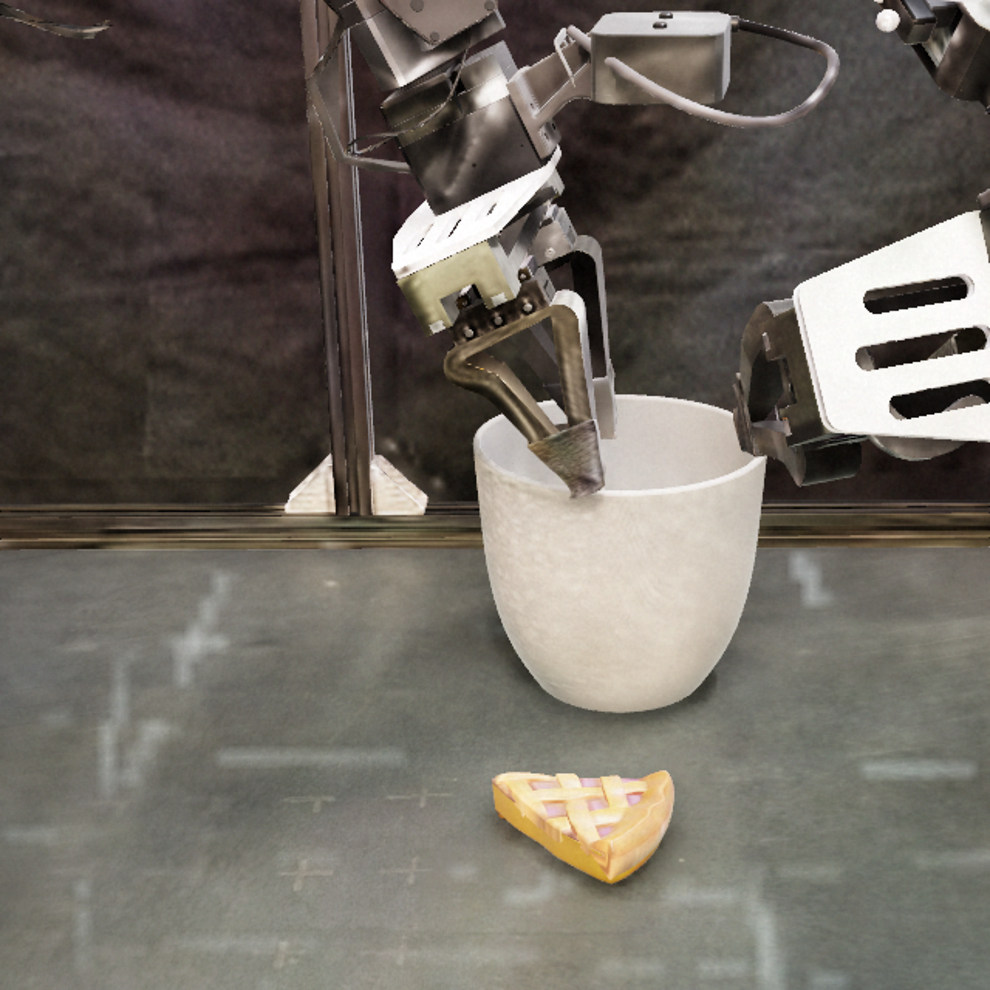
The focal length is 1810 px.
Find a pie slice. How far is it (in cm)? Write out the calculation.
Position in the image: (554, 814)
Edges: (518, 829), (667, 826)
Span in pixels = sqrt((667 - 518)**2 + (829 - 826)**2) = 149 px
Real span ~ 5.8 cm
Depth = focal length * real span / span in pixels = 1810 * 5.8 / 149 = 70.5 cm
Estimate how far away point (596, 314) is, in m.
0.725
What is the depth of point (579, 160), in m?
0.915
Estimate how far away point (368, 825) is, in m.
0.694
